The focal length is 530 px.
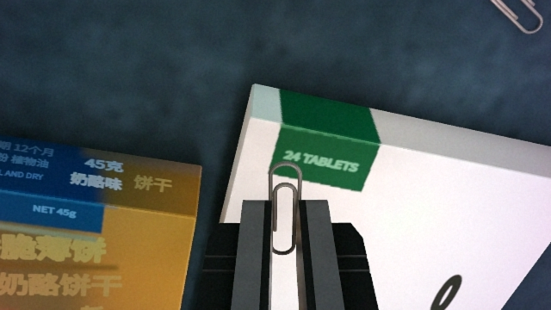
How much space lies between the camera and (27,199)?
6.47 inches

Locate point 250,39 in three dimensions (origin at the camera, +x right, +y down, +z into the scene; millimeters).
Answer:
(-8, -36, 164)

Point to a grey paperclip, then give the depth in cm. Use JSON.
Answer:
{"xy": [297, 196], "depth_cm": 12.2}

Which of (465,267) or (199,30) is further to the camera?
(465,267)

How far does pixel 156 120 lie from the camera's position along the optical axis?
0.181 meters

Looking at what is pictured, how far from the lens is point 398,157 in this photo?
0.162m

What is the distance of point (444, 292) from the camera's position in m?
0.198

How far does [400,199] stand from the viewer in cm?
17.2

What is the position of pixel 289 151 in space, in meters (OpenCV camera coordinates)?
(0.004, -0.001, 0.161)

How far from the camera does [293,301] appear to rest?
201 millimetres

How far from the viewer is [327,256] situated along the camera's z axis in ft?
0.342

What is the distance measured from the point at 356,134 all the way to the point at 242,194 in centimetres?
4.1

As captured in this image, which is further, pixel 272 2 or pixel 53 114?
pixel 53 114

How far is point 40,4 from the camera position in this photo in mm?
158

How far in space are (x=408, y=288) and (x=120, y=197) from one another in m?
0.108

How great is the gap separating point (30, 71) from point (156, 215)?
62mm

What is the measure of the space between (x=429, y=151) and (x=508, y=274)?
0.065m

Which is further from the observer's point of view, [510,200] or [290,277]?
[290,277]
